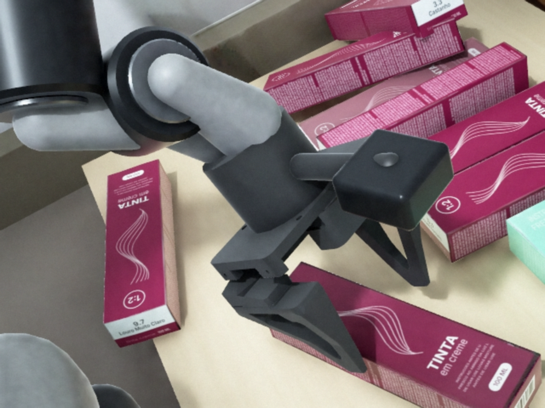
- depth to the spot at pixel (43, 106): 36.0 cm
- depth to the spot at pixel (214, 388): 52.8 cm
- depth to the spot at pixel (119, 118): 37.6 cm
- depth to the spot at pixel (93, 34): 37.0 cm
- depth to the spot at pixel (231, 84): 39.1 cm
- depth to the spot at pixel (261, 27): 78.1 cm
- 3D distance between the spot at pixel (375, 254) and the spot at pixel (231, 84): 22.6 cm
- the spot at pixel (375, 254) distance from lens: 57.3 cm
